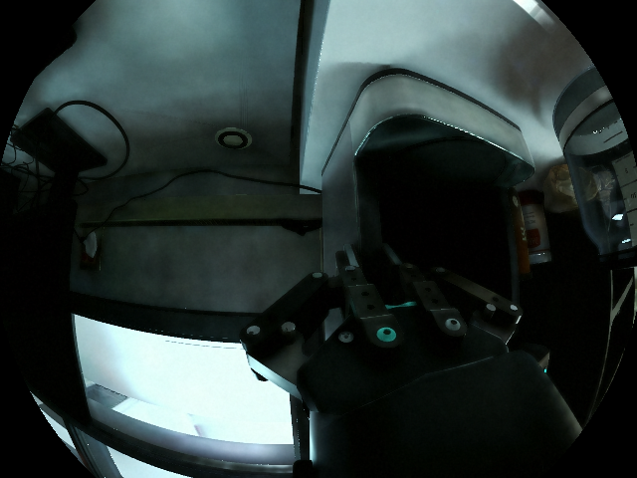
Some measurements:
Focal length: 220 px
Q1. Compare the spot at pixel 524,274 with the spot at pixel 216,248: which one is closer to the camera? Use a full sentence.
A1. Of the spot at pixel 524,274 and the spot at pixel 216,248, the lower depth value goes to the spot at pixel 524,274.

Q2. Which object has the greater depth, the spot at pixel 558,199 or the spot at pixel 387,155? Use a full sentence.
A2. Between the spot at pixel 558,199 and the spot at pixel 387,155, the greater distance from the camera belongs to the spot at pixel 558,199.

Q3. Tell me how far into the scene the spot at pixel 323,205 sits, measured from the camera. Answer in cm. Use a full sentence.
A3. As far as I can tell, the spot at pixel 323,205 is 26.5 cm from the camera.

